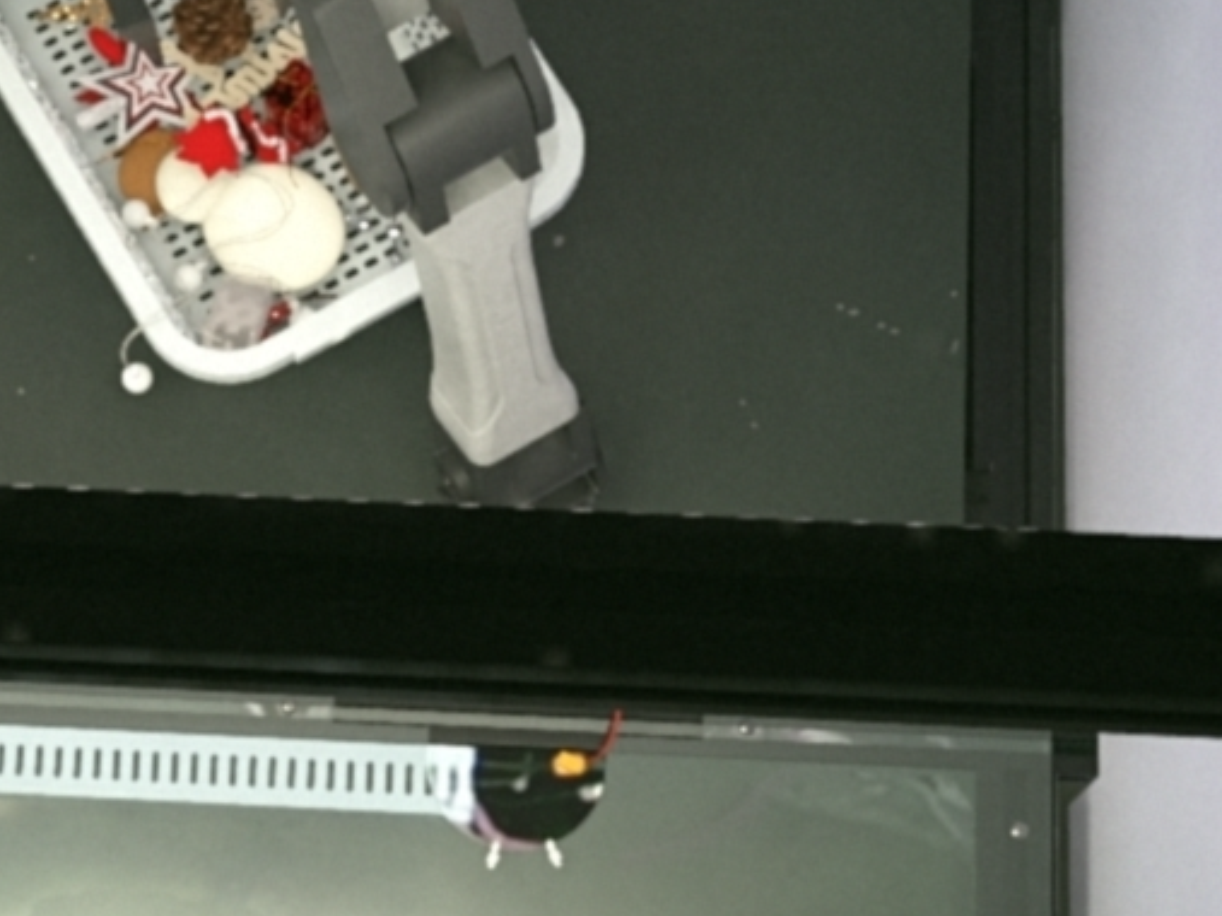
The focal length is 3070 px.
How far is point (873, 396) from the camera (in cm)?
177.2
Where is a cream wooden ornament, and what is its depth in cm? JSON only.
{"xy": [268, 71], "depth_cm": 181.4}
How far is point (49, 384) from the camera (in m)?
1.798
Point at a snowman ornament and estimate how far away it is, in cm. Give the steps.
Location: (172, 181)
Edges: (156, 130), (337, 260)
Size in pixels = sqrt((337 - 156)**2 + (260 - 130)**2) = 223 px
Actual size ~ 13.5 cm
Depth = focal length * actual size / size in pixels = 3070 * 13.5 / 223 = 185.9 cm
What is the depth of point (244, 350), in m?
1.685
